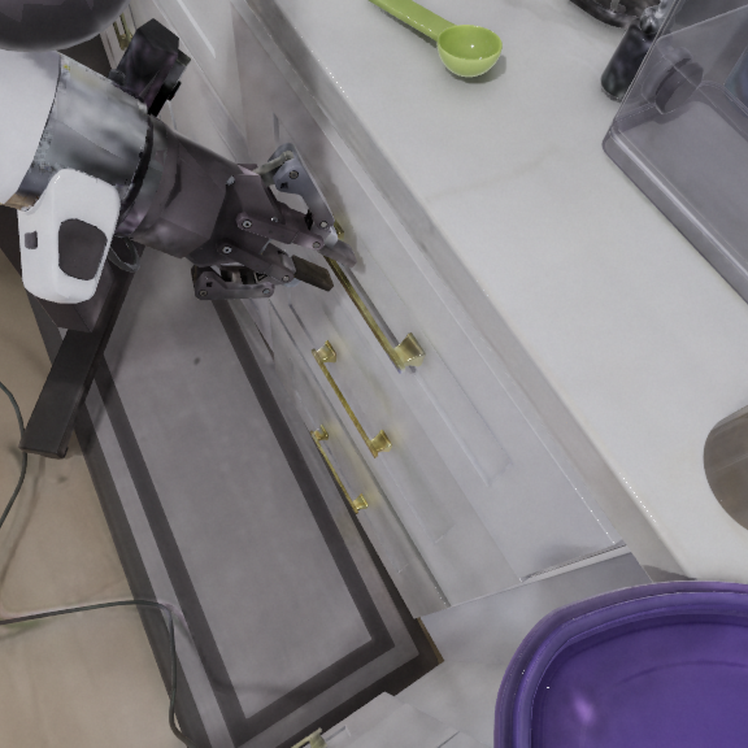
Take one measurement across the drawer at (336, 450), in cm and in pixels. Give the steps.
True size: about 52.0 cm
Endpoints: (271, 339), (432, 612)
Size in pixels = sqrt((432 - 271)^2 + (612 - 339)^2) = 317 px
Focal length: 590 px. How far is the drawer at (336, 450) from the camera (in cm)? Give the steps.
Distance from the camera = focal length * true size / size in pixels = 590 * 52.0 / 317 = 96.8 cm
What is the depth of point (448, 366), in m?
0.433
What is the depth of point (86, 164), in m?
0.307
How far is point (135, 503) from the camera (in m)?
1.122
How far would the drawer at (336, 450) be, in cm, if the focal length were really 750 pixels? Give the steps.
Distance from the camera = focal length * true size / size in pixels = 750 * 52.0 / 317 = 123.0 cm
